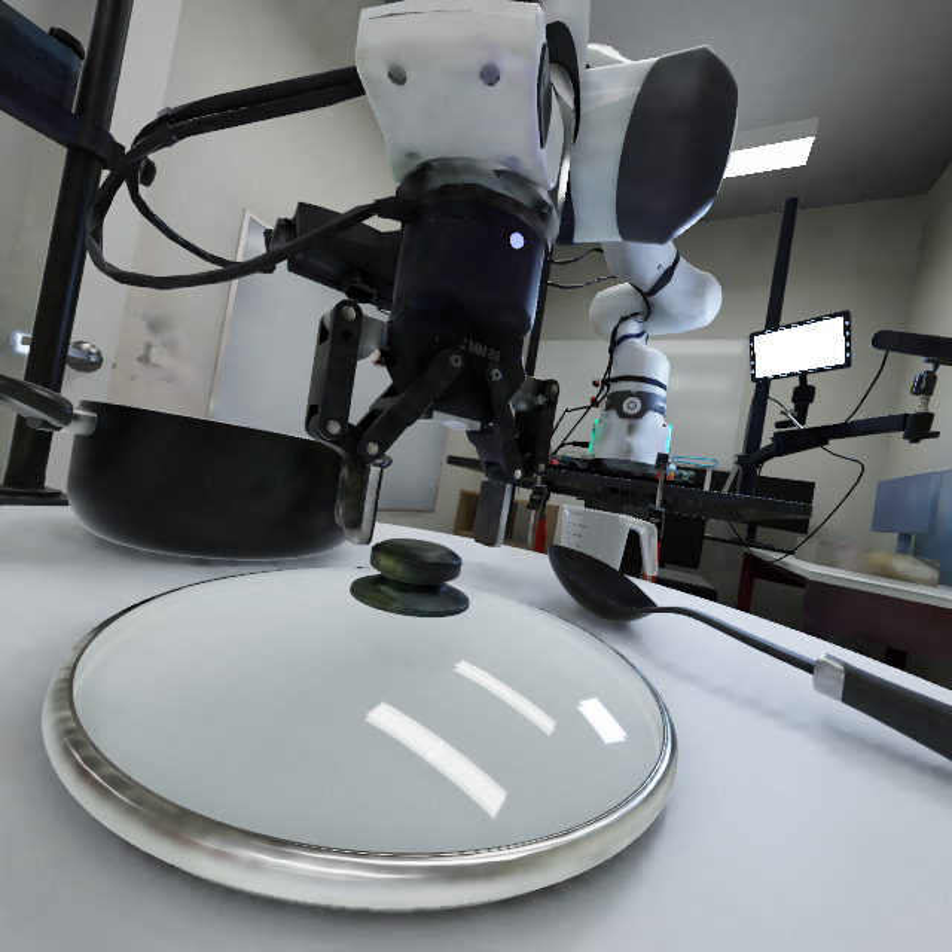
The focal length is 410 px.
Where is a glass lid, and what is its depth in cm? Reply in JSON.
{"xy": [220, 759], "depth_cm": 9.9}
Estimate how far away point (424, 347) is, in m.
0.193
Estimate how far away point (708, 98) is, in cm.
22.4
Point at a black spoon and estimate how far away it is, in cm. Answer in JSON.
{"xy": [594, 576], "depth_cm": 38.6}
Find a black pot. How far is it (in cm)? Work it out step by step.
Position in the image: (116, 487)
Edges: (154, 551), (182, 415)
Span in the image = √((182 − 154)² + (551 − 415)²) = 139 px
Real span ≈ 10.4 cm
Distance = focal length × real span / span in the image = 410 × 10.4 / 139 = 30.7 cm
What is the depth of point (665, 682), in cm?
23.2
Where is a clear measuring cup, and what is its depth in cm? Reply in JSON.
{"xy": [592, 540], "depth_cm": 46.3}
